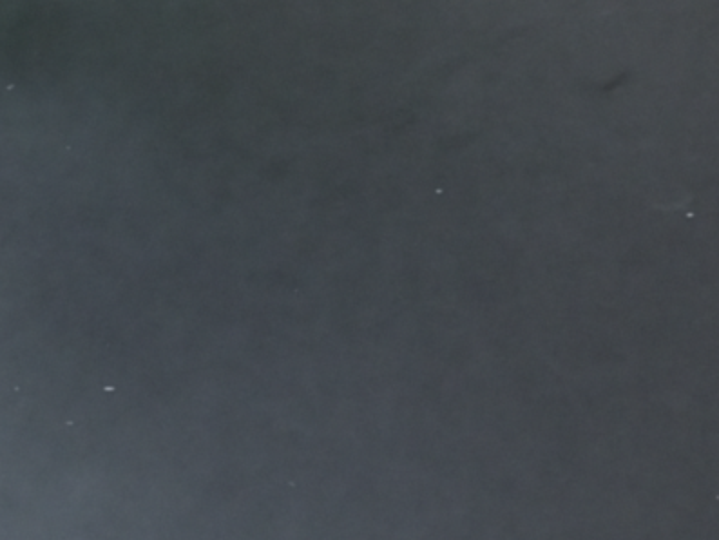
Q: Relative to the camera, is the spot at pixel column 15, row 337 farther off than the spot at pixel column 111, row 20? Reply YES or NO.
A: NO.
Q: Work out how far the spot at pixel column 316, row 89 is from the camera's viewpoint. (Unit: centimetres) Tell me briefly.
A: Close to 47.3 cm.
Q: how about the spot at pixel column 46, row 167, is it farther than 98 cm from the camera
Reply YES or NO.
A: NO.
Q: What depth does the camera see the spot at pixel column 4, row 84 at (centimetres)? Tell me briefly.
A: I'd say 53.9 cm.
Q: Looking at this photo, what's the depth of the spot at pixel column 549, row 203 (centimetres)? Tell me briefly.
A: Looks like 40.2 cm.
